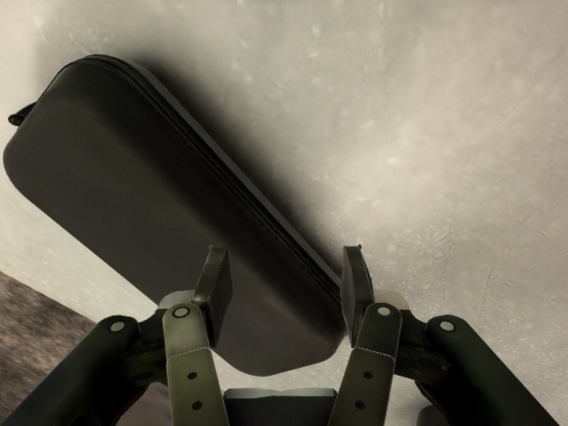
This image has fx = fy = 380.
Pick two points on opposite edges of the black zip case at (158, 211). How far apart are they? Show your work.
Real size ≈ 21.6 cm
Edges: (45, 88), (301, 367)
Size in the image = √((301 − 45)² + (367 − 88)²) = 379 px
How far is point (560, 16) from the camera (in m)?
0.162
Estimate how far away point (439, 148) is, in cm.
20.8
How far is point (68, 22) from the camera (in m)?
0.209
